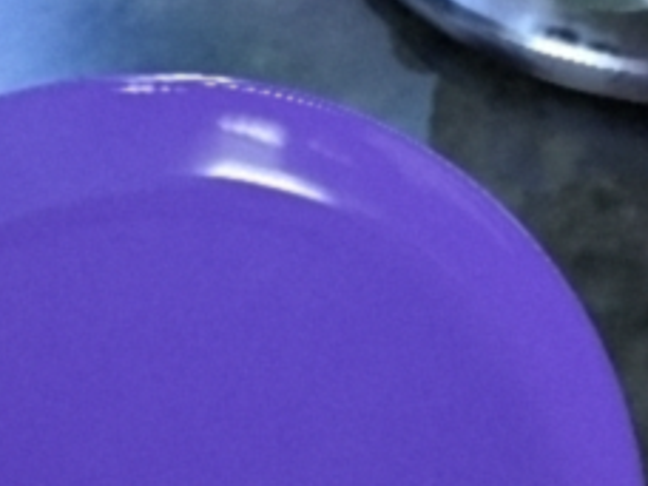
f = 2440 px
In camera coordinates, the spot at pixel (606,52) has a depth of four hundred nineteen millimetres.
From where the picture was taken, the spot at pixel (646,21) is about four hundred nineteen millimetres away.
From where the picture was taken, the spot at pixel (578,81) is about four hundred twenty-eight millimetres away.
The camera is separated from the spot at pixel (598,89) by four hundred twenty-eight millimetres.
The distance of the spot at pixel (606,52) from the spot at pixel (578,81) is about eleven millimetres.
